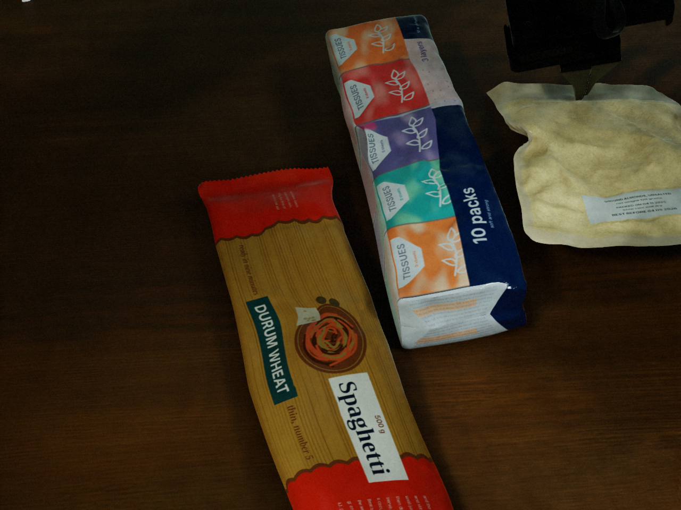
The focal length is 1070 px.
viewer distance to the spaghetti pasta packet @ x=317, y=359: 22.6 inches
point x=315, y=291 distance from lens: 24.2 inches
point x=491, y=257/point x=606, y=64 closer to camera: point x=491, y=257
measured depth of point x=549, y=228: 24.8 inches
